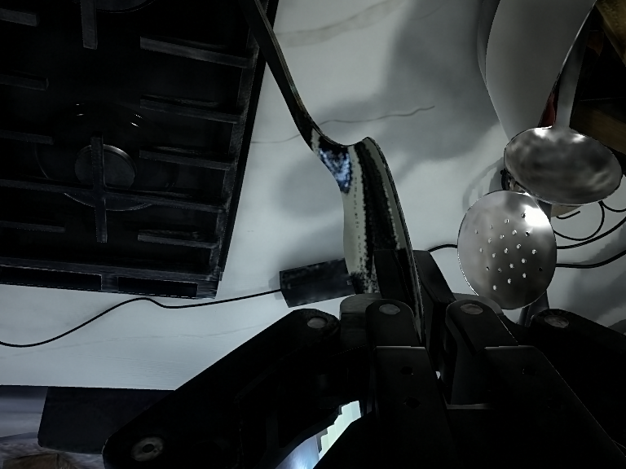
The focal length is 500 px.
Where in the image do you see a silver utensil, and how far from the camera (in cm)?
[377, 221], 18.4 cm

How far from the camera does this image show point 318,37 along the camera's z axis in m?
0.450

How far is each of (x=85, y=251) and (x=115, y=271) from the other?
1.75 inches

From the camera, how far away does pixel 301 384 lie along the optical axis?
124mm

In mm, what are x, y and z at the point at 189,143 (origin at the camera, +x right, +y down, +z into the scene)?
(-134, -99, 545)

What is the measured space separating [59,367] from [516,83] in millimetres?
793

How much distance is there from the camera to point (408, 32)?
0.455 m

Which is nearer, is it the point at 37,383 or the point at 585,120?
the point at 585,120

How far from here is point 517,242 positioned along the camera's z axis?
1.206 ft

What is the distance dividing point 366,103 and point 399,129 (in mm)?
51

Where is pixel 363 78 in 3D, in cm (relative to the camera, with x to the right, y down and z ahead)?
(4.9, -15.1, 48.4)

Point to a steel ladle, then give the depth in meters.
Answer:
[534, 165], 0.327 meters

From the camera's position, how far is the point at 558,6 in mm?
323

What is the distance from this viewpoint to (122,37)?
1.492 ft

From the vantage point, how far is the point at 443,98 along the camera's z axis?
509mm

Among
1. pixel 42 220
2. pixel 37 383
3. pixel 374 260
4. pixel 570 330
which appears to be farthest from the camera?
pixel 37 383

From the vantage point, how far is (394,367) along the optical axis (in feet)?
0.315

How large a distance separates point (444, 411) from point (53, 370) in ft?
2.914

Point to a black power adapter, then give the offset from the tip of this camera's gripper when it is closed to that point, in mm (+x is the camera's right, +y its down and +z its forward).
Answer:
[324,279], offset (-13, 45, 492)

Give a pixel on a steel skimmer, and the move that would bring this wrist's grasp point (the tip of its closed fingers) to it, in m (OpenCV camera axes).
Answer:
[528,289], offset (0.127, 0.025, 0.191)

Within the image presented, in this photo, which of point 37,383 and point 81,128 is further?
point 37,383

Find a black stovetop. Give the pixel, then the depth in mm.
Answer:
(238, 120), 468 mm
